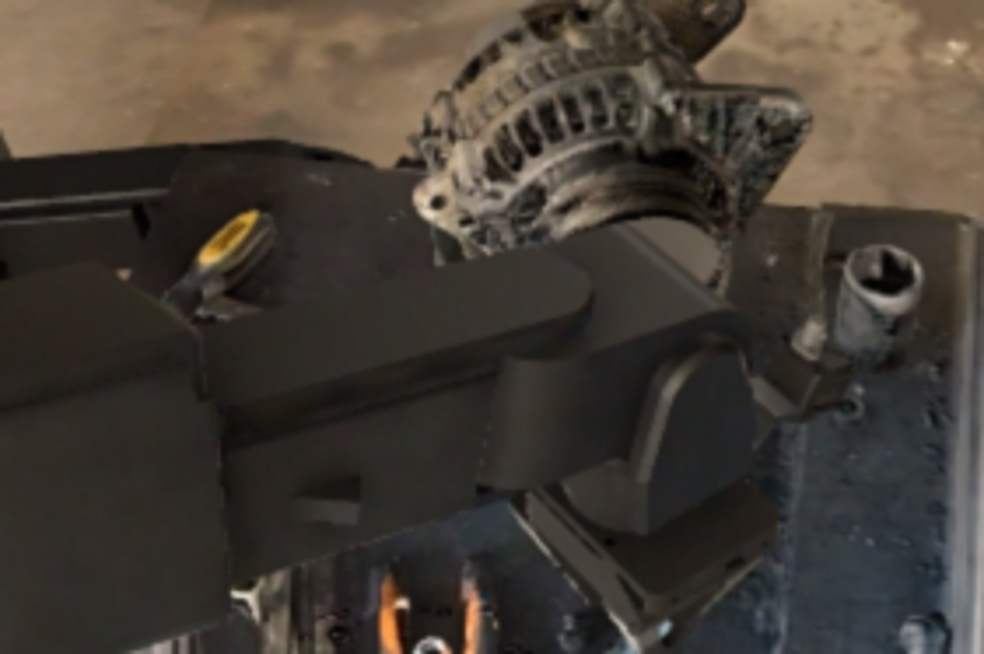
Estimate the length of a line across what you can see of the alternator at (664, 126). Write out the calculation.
Physical size ≈ 16.7 cm
Opposite edges: (435, 94), (801, 145)
Apparent size = sqrt((801 - 435)^2 + (145 - 94)^2) = 370 px
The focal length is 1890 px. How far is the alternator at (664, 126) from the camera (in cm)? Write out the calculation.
Depth = focal length * physical size / apparent size = 1890 * 16.7 / 370 = 85.3 cm
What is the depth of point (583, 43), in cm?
85.3
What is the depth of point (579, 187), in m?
0.82
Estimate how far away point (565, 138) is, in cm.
82.0
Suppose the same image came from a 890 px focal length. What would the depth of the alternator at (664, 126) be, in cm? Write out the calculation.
Depth = focal length * physical size / apparent size = 890 * 16.7 / 370 = 40.2 cm
